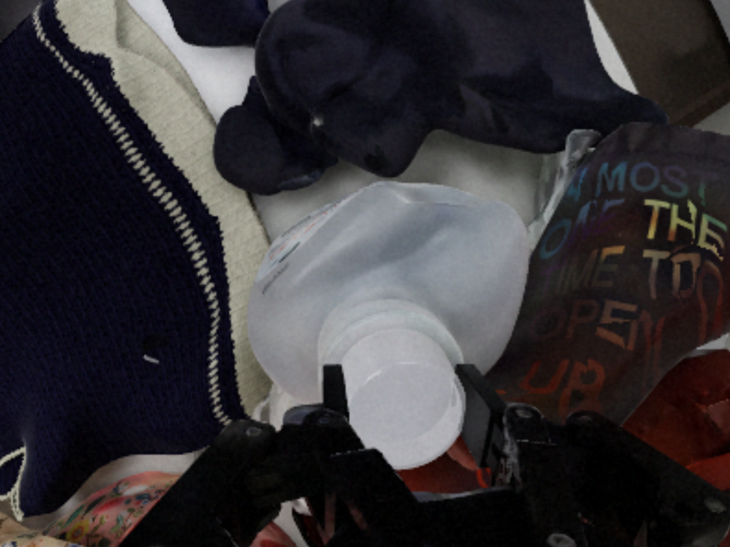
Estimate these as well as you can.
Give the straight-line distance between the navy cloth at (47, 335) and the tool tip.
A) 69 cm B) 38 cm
B) 38 cm

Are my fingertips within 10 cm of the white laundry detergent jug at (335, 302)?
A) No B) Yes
B) Yes

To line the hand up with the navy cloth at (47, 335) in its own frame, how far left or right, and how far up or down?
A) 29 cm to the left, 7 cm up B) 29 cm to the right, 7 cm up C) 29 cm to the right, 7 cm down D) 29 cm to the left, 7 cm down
D) 29 cm to the left, 7 cm down

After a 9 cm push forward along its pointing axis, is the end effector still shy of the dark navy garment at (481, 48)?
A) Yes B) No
A) Yes

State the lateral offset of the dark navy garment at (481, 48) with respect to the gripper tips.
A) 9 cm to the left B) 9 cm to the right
B) 9 cm to the right

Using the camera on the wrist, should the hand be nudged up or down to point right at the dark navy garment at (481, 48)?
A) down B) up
B) up

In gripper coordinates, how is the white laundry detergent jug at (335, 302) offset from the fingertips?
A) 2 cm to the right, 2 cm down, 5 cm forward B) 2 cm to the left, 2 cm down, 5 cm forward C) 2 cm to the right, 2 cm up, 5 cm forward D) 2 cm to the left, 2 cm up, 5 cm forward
D) 2 cm to the left, 2 cm up, 5 cm forward

